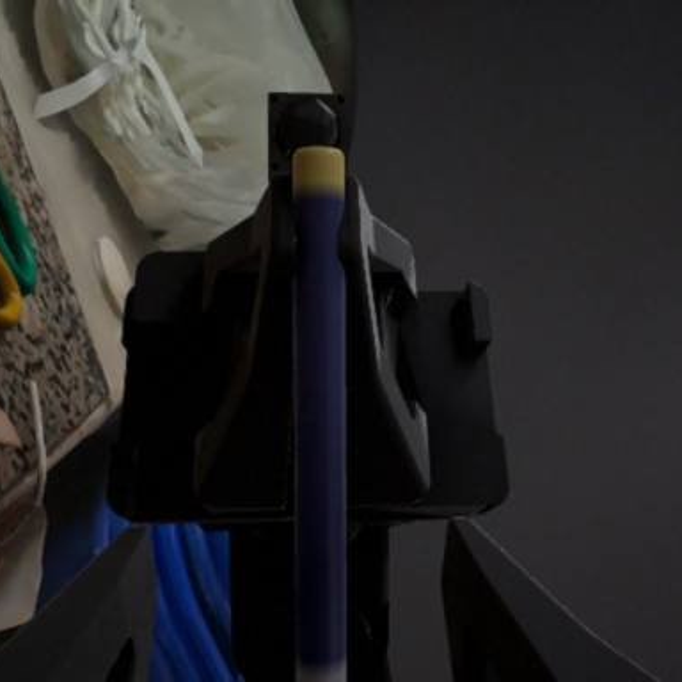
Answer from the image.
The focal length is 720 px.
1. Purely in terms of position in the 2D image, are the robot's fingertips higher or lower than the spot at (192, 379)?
lower
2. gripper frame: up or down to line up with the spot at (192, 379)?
down
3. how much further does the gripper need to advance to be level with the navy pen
approximately 1.6 cm
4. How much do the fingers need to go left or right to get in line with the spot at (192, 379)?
left by 3.1 cm
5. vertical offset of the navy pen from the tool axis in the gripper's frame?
up by 2.7 cm
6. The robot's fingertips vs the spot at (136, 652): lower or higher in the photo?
higher
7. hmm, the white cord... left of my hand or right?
left
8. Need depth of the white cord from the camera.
approximately 35.1 cm
